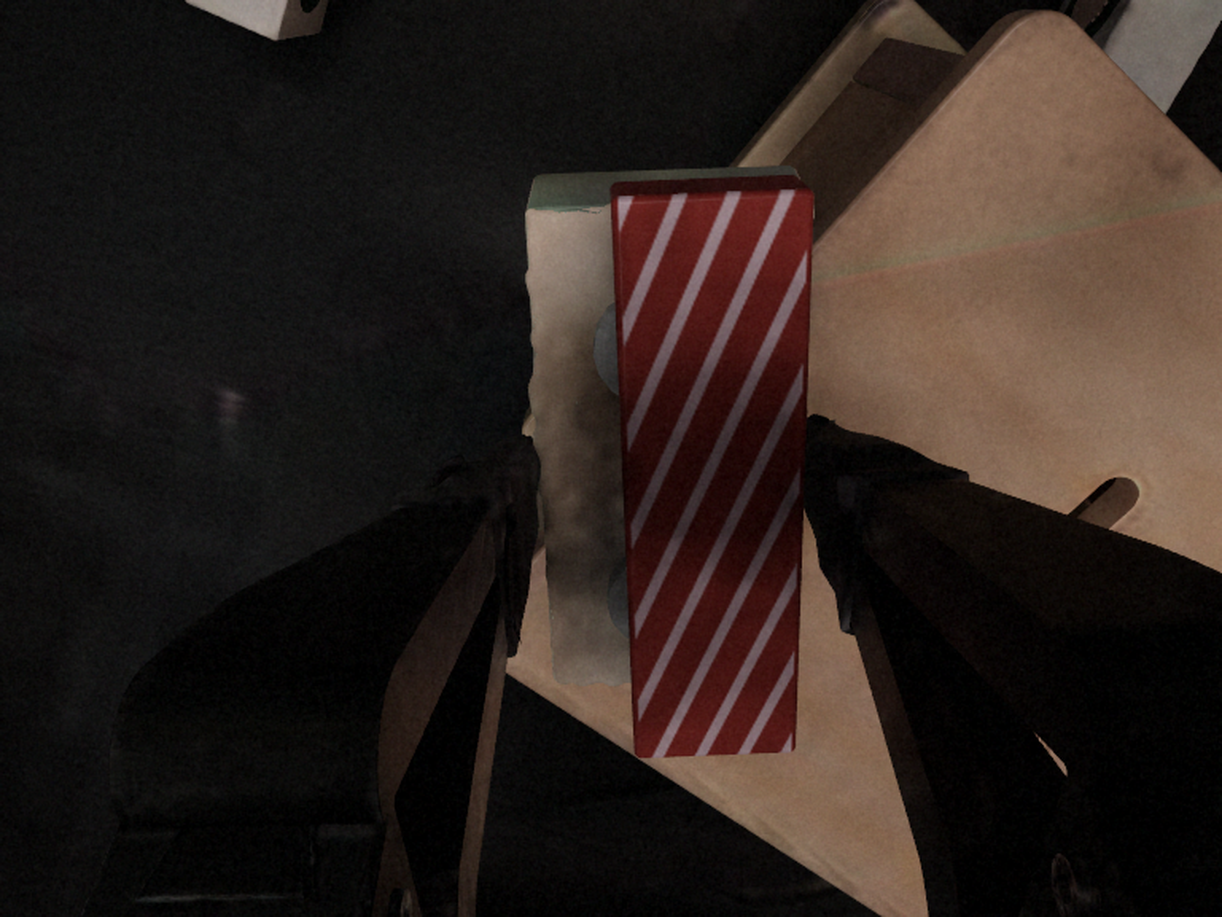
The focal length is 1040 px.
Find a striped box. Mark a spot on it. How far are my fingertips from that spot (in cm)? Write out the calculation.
Where the fingertips would meet: pixel (665, 448), depth ≈ 15.0 cm
Striped box: pixel (715, 304), depth ≈ 11.6 cm
Ahead = object depth - fingertip depth = 11.6 - 15.0 = -3.4 cm
Right of the fingertips ≈ 0.4 cm
Down from the fingertips ≈ -1.6 cm
Total distance = √(ahead² + right² + down²) = √((-3.4)² + 0.4² + (-1.6)²) = 3.8 cm
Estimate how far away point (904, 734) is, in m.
0.12
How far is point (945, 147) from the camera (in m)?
0.16
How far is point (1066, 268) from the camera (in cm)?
17.0
